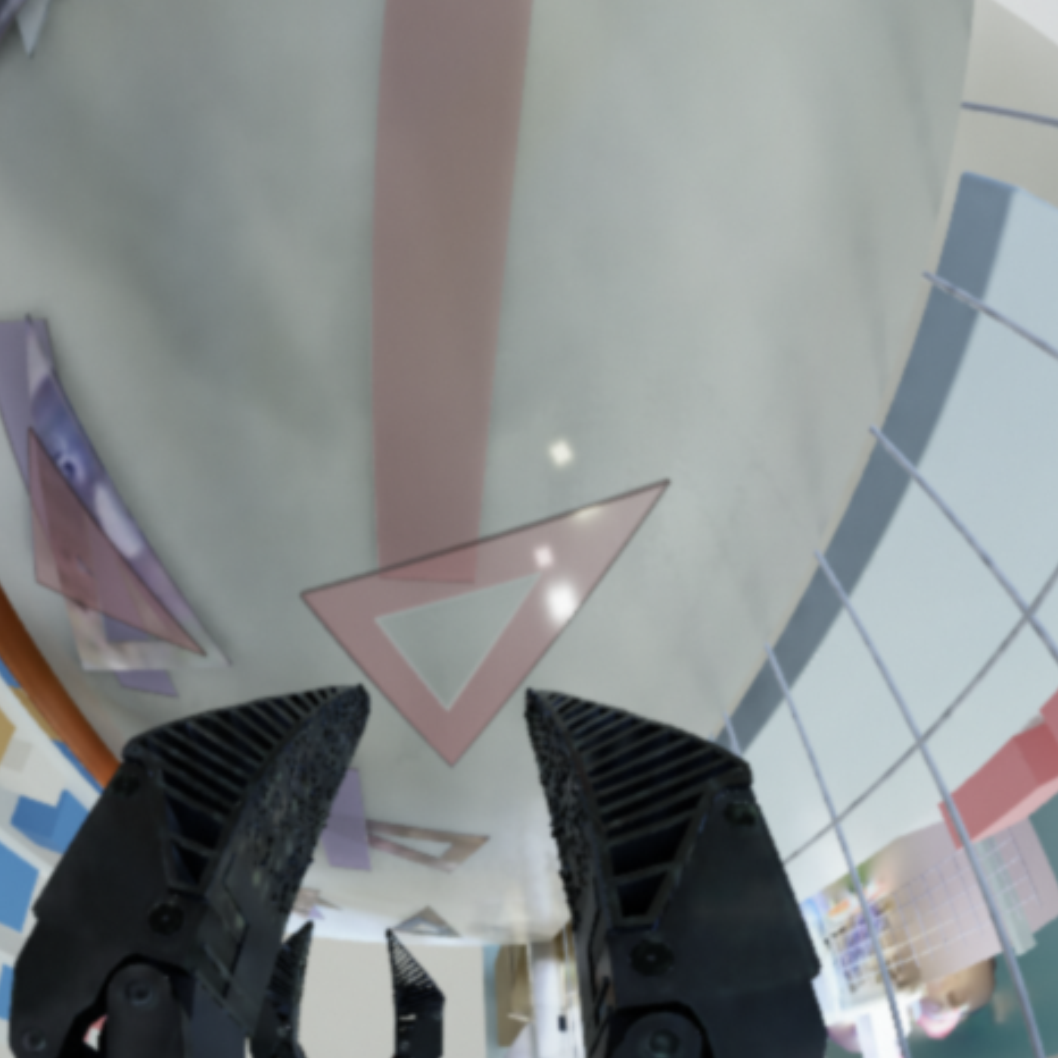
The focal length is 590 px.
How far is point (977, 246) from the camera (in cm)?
12.6
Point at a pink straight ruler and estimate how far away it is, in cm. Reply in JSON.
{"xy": [455, 141], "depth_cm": 10.5}
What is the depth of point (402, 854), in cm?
30.3
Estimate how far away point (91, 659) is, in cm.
18.8
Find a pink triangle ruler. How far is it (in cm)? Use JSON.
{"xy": [564, 561], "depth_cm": 10.1}
